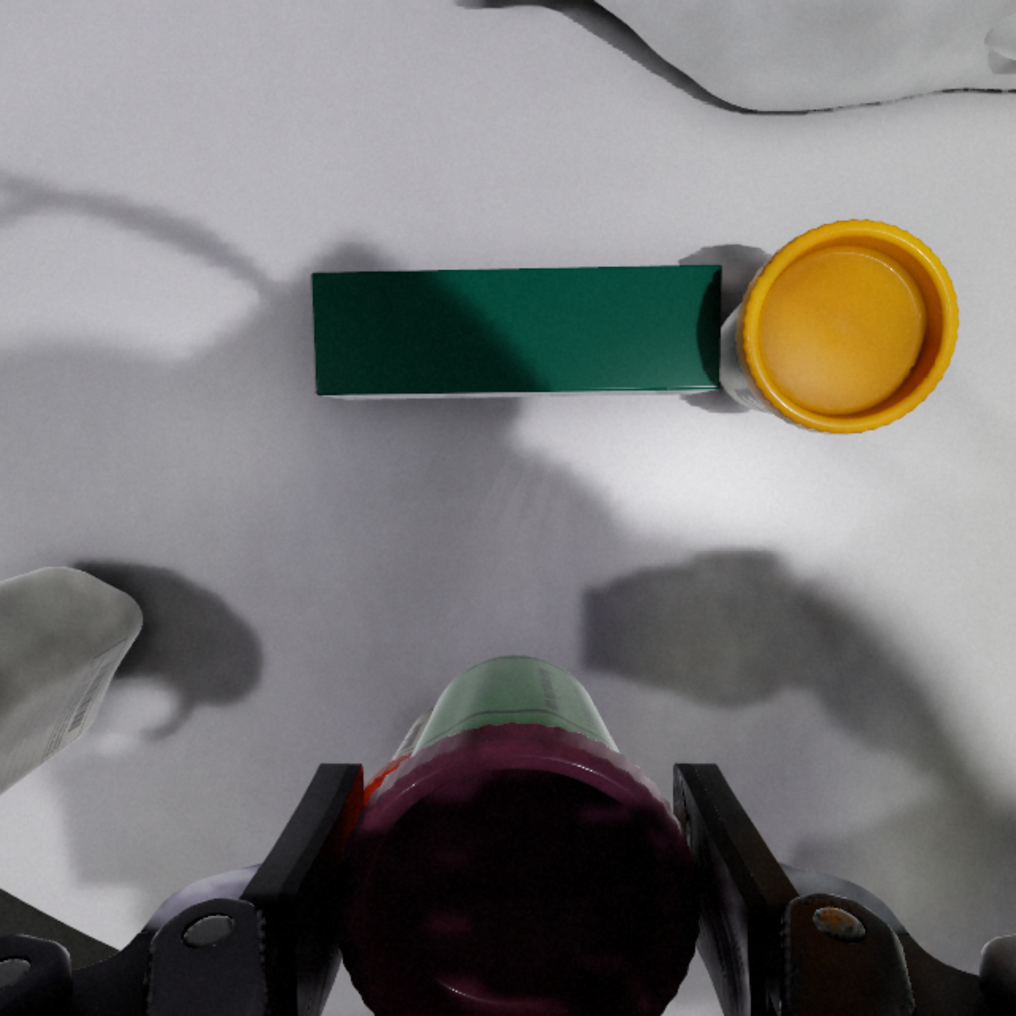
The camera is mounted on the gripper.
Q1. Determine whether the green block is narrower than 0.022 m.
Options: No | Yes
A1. No

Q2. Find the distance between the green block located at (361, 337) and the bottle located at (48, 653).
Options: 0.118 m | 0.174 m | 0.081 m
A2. 0.118 m

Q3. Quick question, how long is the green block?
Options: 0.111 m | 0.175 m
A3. 0.111 m

